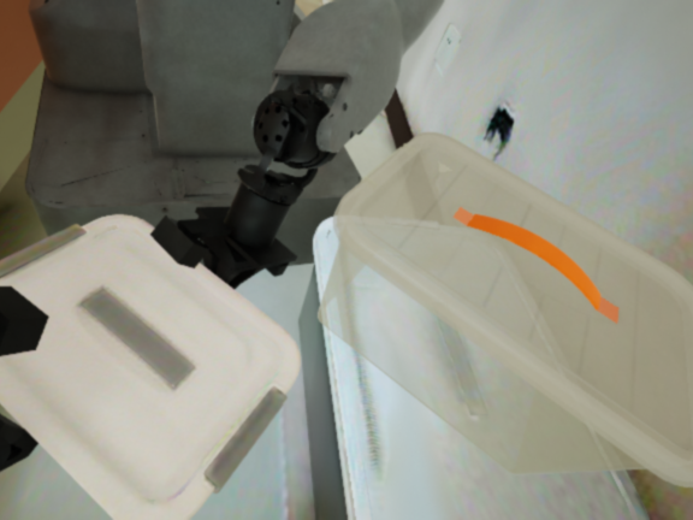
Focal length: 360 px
Estimate how far the spot at 591,486 lies from the spot at 166,46 in the physical scene. (Unit: centimeters)
They're about 71 cm apart.
What's the camera depth reading for the small white lidded box located at 240,444? (Unit: centimeters)
Depth: 29 cm.
Estimate how far the small white lidded box located at 240,444 lies from the spot at 135,53 in the physical scene. (Unit: centimeters)
Somewhere around 61 cm.
Tell me how far into the scene the spot at 135,53 sits, measured from the camera. (Unit: centimeters)
I'd estimate 56 cm.
Looking at this photo, what's the depth of the spot at 189,488? (Unit: centimeters)
Depth: 26 cm.
Along the viewing direction, how far away is the spot at 410,502? (Unit: centimeters)
35 cm, roughly.
How far back from the lens is the spot at 591,486? (Unit: centimeters)
It's about 43 cm away.
